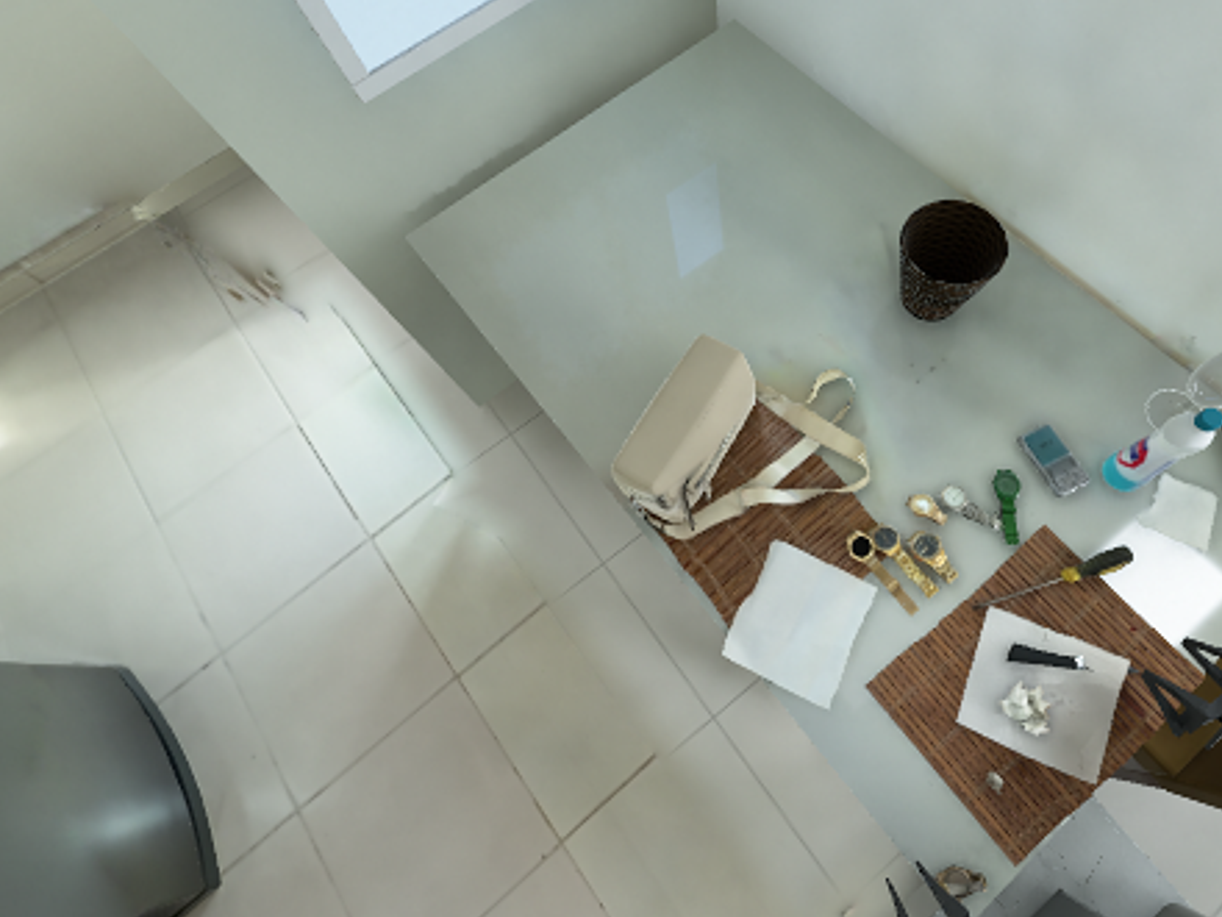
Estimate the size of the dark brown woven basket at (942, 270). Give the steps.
Real size ≈ 19.7 cm
Opposite edges: (953, 200), (953, 313)
Size in pixels = 313 - 200 = 113 px
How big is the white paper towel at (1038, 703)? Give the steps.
Real size ≈ 19.0 cm
Opposite edges: (1020, 752), (1064, 636)
Size in pixels = sqrt((1064 - 1020)^2 + (752 - 636)^2) = 124 px
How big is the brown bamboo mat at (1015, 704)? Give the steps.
Real size ≈ 41.0 cm
Opposite edges: (939, 777), (1124, 602)
Size in pixels = sqrt((1124 - 939)^2 + (777 - 602)^2) = 255 px
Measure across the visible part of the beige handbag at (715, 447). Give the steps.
Real size ≈ 34.2 cm
Opposite edges: (642, 415), (821, 494)
Size in pixels = sqrt((821 - 642)^2 + (494 - 415)^2) = 196 px
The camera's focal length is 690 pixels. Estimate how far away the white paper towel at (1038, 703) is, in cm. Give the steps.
Distance from the camera = focal length * real size / size in pixels = 690 * 19.0 / 124 = 105.7 cm
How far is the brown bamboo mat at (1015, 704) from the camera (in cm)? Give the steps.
Distance from the camera = focal length * real size / size in pixels = 690 * 41.0 / 255 = 110.9 cm
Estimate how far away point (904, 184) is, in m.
1.447
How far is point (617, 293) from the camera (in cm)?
139.7
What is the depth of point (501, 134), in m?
1.550
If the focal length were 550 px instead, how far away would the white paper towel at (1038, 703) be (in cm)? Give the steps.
Distance from the camera = focal length * real size / size in pixels = 550 * 19.0 / 124 = 84.3 cm
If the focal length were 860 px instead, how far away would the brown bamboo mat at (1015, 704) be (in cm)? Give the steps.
Distance from the camera = focal length * real size / size in pixels = 860 * 41.0 / 255 = 138.3 cm
